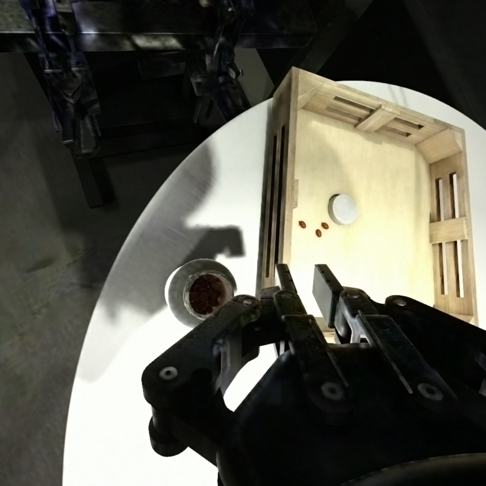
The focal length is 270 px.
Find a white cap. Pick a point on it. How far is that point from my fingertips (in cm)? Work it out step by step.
Where the fingertips would meet: pixel (299, 278), depth ~ 17.0 cm
White cap: pixel (348, 210), depth ~ 34.4 cm
Forward = object depth - fingertip depth = 34.4 - 17.0 = 17.4 cm
Right of the fingertips ~ 10.1 cm
Down from the fingertips ~ -6.6 cm
Distance = sqrt(forward**2 + right**2 + down**2) = sqrt(17.4**2 + 10.1**2 + (-6.6)**2) = 21.2 cm
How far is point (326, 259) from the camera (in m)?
0.335
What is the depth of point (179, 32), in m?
0.352
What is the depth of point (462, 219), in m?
0.359
